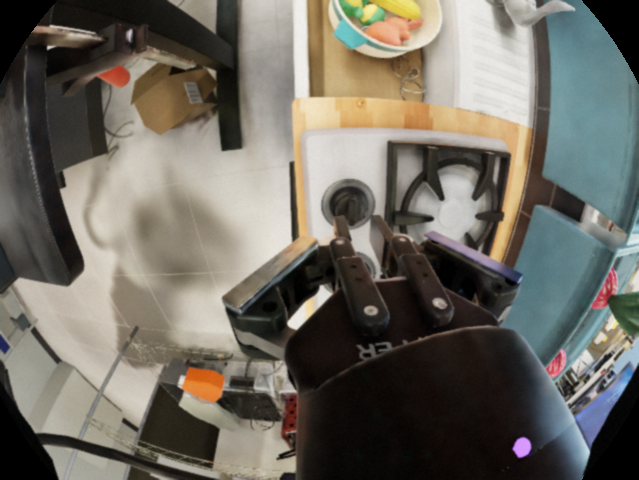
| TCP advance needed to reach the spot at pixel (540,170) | 0.043 m. |
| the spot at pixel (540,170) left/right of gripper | Right. |
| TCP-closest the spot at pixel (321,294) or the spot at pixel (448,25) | The spot at pixel (321,294). |
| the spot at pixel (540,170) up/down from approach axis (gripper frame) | Up 0.053 m. |
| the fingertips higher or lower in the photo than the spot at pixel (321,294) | Higher. |
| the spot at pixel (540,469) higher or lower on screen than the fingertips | Lower. |
